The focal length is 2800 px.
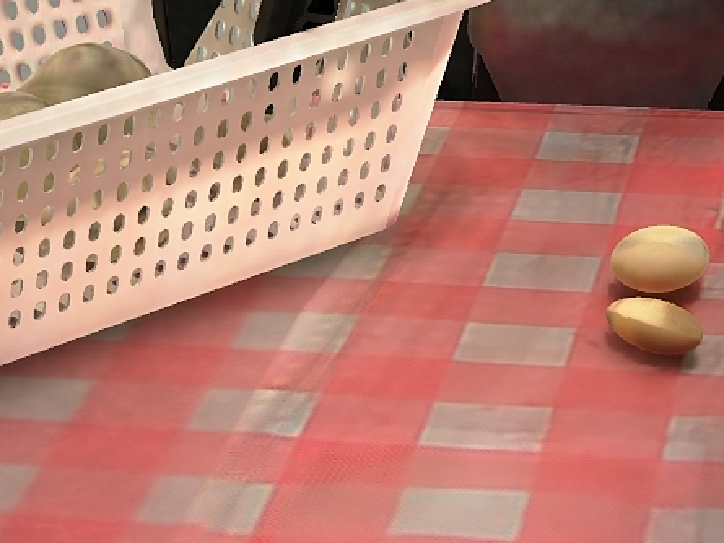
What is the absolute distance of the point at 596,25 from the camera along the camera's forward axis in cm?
127.0

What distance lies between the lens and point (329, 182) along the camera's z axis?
967 millimetres

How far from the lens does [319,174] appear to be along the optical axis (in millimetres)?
961

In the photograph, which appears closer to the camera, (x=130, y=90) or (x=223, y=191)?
(x=130, y=90)

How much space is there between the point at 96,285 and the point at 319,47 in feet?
0.351

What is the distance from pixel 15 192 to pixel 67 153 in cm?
2.1

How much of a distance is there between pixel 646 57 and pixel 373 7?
0.281 meters

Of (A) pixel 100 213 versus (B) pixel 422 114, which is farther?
(B) pixel 422 114

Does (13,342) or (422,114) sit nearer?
(13,342)

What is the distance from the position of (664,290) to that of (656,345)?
0.049 m

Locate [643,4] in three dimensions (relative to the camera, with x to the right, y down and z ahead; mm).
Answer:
(128, -121, 1265)

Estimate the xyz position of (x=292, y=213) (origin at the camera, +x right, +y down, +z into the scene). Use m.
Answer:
(-0.024, -0.020, 0.963)

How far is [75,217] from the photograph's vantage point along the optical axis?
2.934 ft

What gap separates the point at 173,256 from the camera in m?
0.935

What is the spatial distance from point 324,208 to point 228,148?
61mm

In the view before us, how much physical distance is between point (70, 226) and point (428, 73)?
5.85 inches

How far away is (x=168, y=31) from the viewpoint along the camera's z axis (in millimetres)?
1016

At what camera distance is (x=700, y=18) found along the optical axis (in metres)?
1.263

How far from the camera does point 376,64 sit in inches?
37.36

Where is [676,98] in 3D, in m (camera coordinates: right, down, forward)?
(0.144, -0.079, 1.278)

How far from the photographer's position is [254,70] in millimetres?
893
